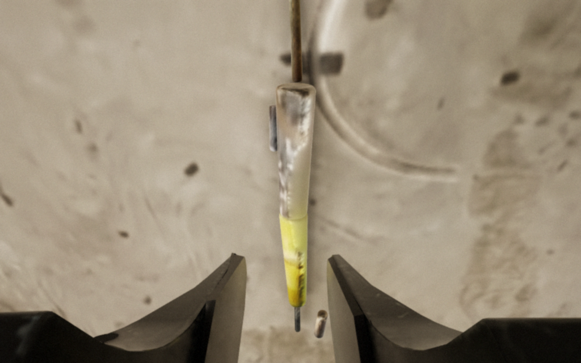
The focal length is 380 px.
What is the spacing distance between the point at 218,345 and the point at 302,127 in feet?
0.30

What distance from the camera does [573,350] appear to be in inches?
1.22

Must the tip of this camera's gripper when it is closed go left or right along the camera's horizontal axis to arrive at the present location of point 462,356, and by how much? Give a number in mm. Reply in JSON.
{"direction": "right", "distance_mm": 20}

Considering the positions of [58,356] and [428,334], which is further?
[428,334]

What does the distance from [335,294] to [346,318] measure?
23 millimetres

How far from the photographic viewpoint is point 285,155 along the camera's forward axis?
0.17 metres

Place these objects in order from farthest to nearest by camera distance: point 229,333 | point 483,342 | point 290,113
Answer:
point 290,113 > point 229,333 > point 483,342

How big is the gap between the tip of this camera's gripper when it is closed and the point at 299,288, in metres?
0.07

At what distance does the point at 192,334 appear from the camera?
8.2 centimetres

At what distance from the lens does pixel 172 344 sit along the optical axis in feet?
0.22

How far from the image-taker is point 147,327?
0.08 m

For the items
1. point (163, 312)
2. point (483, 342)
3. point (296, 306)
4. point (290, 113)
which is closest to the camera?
point (483, 342)

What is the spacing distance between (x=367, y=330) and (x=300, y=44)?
0.11 metres

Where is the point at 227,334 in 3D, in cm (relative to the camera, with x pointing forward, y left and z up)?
(10.8, 1.8, -4.3)

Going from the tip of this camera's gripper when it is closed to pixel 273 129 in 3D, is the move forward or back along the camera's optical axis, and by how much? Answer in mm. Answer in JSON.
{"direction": "forward", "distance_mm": 25}

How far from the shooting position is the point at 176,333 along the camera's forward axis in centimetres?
7.5

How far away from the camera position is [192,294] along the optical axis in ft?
0.33

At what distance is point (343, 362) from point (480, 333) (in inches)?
3.24

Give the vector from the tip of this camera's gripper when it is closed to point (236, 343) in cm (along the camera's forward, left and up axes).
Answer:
(-1.7, 1.5, -2.7)

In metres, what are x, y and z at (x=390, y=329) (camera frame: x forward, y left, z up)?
(0.074, -0.019, -0.029)

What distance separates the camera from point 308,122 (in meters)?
0.16

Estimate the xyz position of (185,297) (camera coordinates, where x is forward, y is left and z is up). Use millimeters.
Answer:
(98, 27, -30)

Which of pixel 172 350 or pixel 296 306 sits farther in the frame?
pixel 296 306

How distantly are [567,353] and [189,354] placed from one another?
6.9cm

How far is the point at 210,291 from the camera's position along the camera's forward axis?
10.2cm
